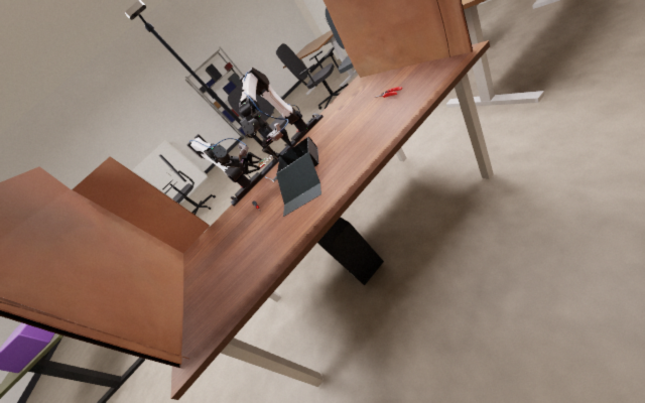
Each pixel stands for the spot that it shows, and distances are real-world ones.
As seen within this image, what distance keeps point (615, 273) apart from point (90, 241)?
1967mm

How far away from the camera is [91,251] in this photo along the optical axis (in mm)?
886

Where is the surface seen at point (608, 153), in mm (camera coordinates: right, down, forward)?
(1351, -226, 1129)

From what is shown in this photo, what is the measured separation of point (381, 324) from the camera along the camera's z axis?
1233 millimetres

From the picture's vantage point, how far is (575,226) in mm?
1024

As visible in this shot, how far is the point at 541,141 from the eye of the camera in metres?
1.36

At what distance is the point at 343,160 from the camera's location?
1.02 metres

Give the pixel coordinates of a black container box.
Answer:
(296, 183)

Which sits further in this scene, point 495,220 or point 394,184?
point 394,184

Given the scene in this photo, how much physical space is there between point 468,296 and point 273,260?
0.90 m

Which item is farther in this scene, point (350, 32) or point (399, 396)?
point (350, 32)

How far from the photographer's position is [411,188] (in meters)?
1.72

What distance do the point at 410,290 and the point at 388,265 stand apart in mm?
205

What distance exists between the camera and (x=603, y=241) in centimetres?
94.3

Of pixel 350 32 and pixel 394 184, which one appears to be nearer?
pixel 350 32

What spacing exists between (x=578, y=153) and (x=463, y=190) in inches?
21.04

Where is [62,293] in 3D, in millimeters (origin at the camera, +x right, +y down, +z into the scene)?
(-741, 263, 681)

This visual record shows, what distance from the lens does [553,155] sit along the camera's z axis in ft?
4.18
